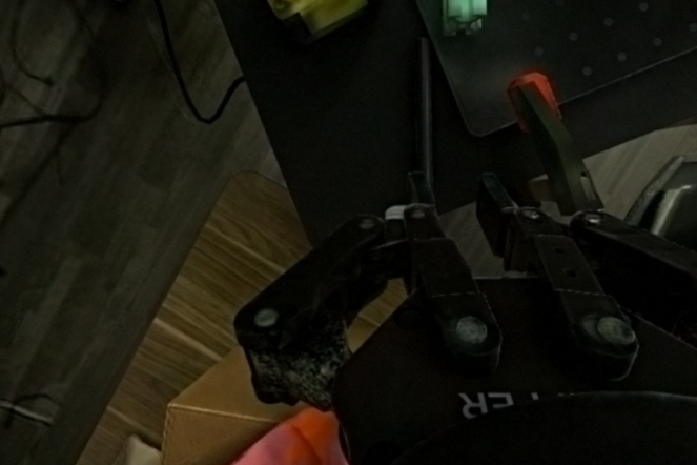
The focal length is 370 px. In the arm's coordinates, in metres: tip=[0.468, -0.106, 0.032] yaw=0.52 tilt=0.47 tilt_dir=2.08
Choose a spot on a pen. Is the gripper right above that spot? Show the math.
Pen: pixel (423, 147)
Spot straight below the gripper: (432, 200)
Gap right in the image ≈ -0.005 m
Gap up in the image ≈ 0.038 m
Image right, in the arm's axes = (cos(yaw), sin(yaw)) = (cos(0.52), sin(0.52)) = (0.868, 0.497)
Image up, in the arm's axes = (-sin(yaw), cos(yaw)) = (-0.497, 0.868)
Move = gap right * image right + gap up * image up = -0.005 * (0.868, 0.497) + 0.038 * (-0.497, 0.868) = (-0.023, 0.030) m
New position = tip + move = (0.468, -0.106) + (-0.023, 0.030) = (0.445, -0.076) m
Length of the move = sqrt((-0.023)^2 + 0.030^2) = 0.038 m
Lined up (within 0.02 m)? 0.038 >= 0.02, so no
